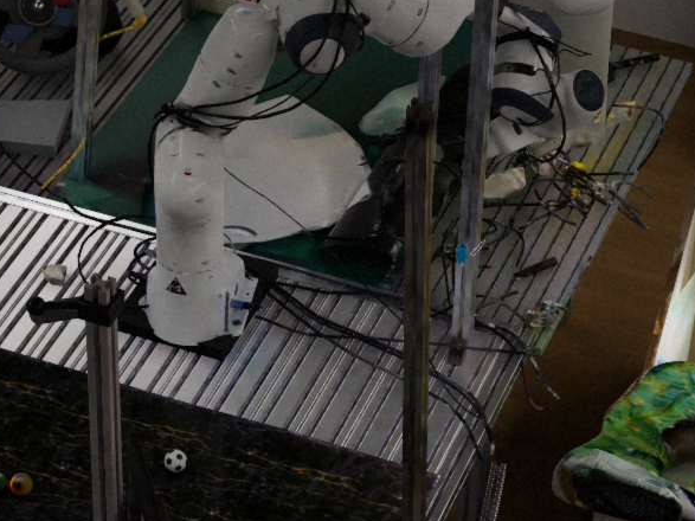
Input: How far does the camera sit from the grey box at (38,116)? Give it in m.
Output: Its depth is about 4.92 metres.
Input: depth of the spot at pixel (682,169) relative to the spot at pixel (269,50), how much more
Give it in m.
Output: My estimate is 2.02 metres.
Input: Which one's nearer, the spot at pixel (323,165) or the spot at pixel (436,36)?
Output: The spot at pixel (436,36), it seems.
Input: the depth at the spot at pixel (502,282)? Give it in m.
Output: About 4.63 metres from the camera.
Input: Tell me if the spot at pixel (392,246) is beyond 3 metres from the camera. True or false?
Output: True.
Input: Kindly provide the distance between the grey box at (38,116) and the spot at pixel (392,246). Give it in m.
Output: roughly 0.79 metres
